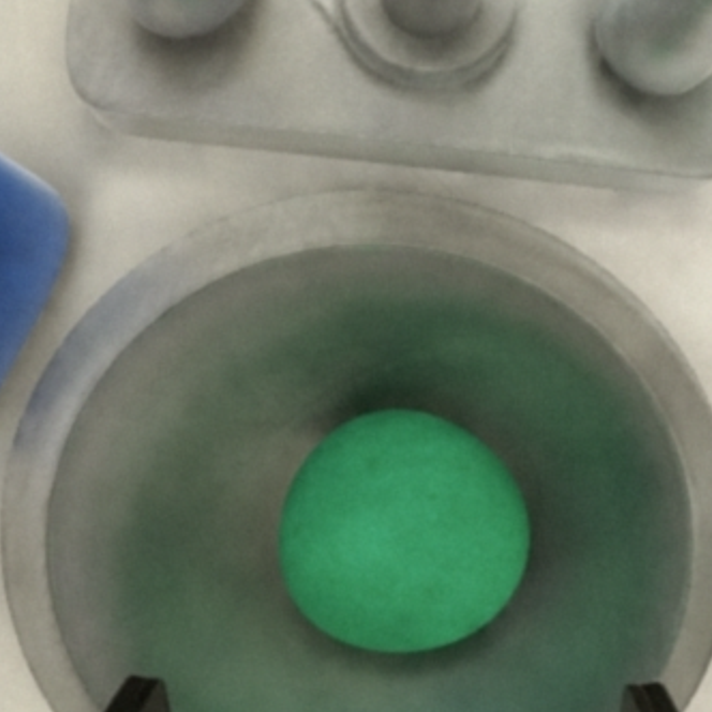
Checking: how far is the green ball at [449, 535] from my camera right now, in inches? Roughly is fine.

Approximately 6 in.

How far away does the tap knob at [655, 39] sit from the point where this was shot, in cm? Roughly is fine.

Approximately 12 cm.

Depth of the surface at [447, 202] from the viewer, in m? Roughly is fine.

Approximately 0.15 m.

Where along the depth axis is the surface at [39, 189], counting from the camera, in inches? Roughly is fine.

Approximately 5 in.

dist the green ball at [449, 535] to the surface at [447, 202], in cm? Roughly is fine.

Approximately 7 cm.

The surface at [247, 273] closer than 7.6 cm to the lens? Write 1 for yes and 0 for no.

0

